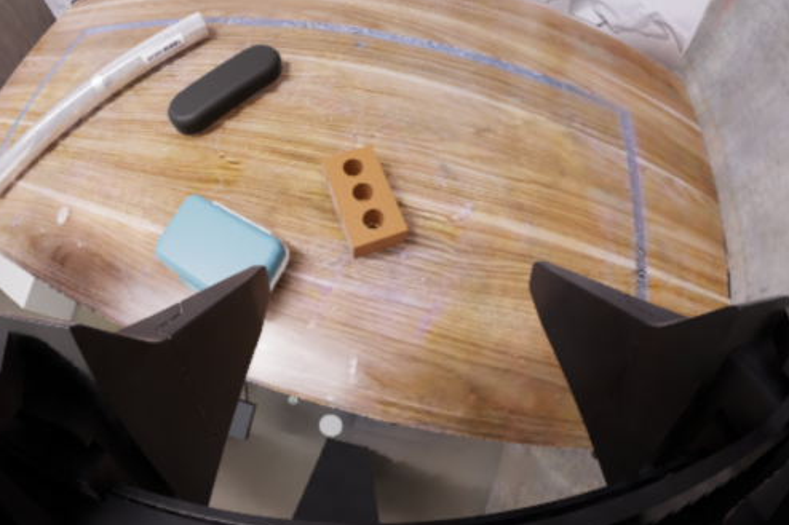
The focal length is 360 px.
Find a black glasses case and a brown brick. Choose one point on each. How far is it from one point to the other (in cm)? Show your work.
Black glasses case: at (184, 115), depth ≈ 34.4 cm
Brown brick: at (344, 179), depth ≈ 32.8 cm
Gap in the image plane ≈ 21.2 cm
Depth gap = 34.4 − 32.8 = 1.6 cm
Total distance = √(gap in the image plane² + depth gap²) = √(21.2² + 1.6²) = 21.3 cm
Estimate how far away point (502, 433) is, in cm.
29.6
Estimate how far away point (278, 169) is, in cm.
36.6
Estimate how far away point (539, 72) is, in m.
0.450
